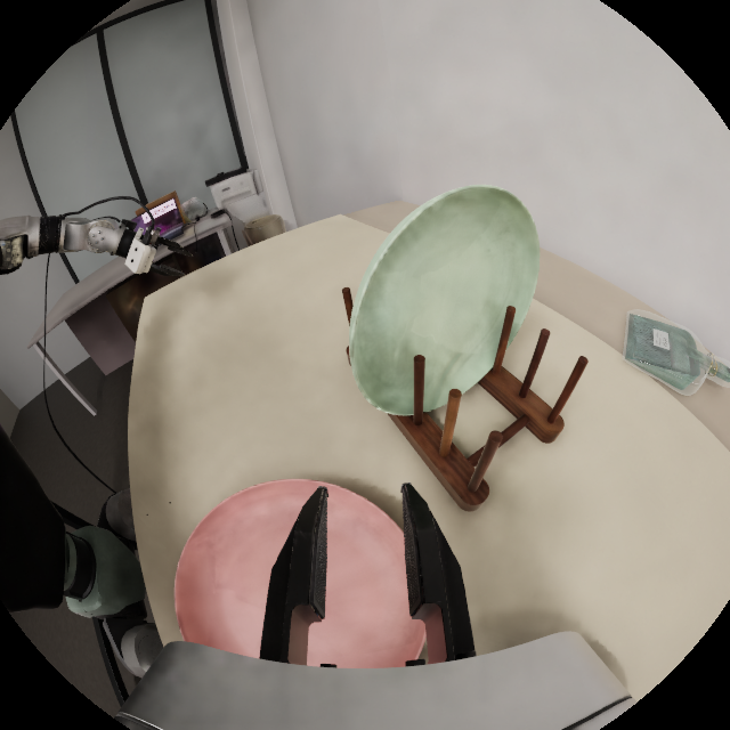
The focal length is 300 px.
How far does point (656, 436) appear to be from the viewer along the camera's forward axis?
8.13 inches

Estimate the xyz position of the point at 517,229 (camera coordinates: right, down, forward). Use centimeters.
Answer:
(12.3, -10.9, 20.2)

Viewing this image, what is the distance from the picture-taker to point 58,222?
24.8cm

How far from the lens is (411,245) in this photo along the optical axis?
0.581ft

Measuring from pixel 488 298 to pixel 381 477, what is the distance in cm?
18.5

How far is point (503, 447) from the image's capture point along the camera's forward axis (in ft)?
0.80

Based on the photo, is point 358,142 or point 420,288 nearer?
point 420,288

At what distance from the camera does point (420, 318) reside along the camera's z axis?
0.725 feet

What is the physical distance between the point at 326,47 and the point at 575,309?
45.47 inches

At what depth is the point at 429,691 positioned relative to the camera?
0.01 metres

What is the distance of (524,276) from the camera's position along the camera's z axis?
9.40 inches

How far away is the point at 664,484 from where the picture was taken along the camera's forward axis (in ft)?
0.56

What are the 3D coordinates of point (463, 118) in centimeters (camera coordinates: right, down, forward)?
(21.9, -54.9, 48.0)

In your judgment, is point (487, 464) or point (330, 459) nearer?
point (487, 464)

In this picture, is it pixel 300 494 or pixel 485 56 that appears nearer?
pixel 300 494

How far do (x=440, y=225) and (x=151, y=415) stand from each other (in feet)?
1.30

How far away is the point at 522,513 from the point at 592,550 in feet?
0.24
